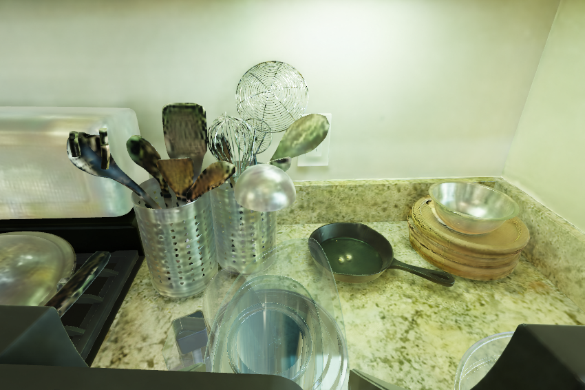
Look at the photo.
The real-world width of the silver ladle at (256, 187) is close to 8 centimetres.
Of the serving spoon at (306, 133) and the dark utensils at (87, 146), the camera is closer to the dark utensils.
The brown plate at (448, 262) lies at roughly 56 centimetres from the camera.
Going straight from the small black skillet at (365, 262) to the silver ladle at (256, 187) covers 32 centimetres.
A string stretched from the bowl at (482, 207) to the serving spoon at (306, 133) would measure 38 centimetres.
